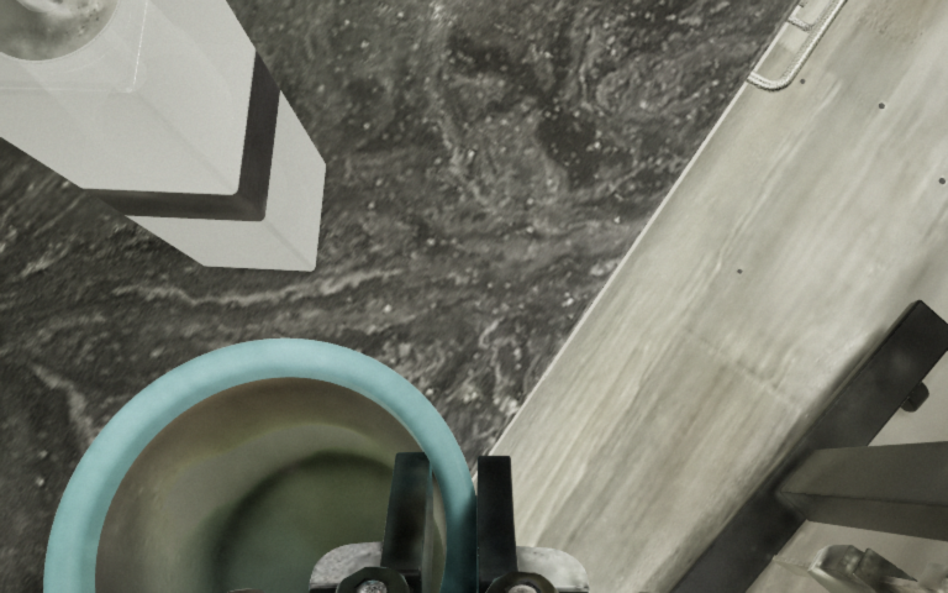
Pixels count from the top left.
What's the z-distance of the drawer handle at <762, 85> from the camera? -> Approx. 44.6 cm
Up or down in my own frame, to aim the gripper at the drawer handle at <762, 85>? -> Up
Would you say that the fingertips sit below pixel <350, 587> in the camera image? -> No
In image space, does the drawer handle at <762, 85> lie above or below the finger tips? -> Above
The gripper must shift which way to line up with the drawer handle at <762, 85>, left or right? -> Right
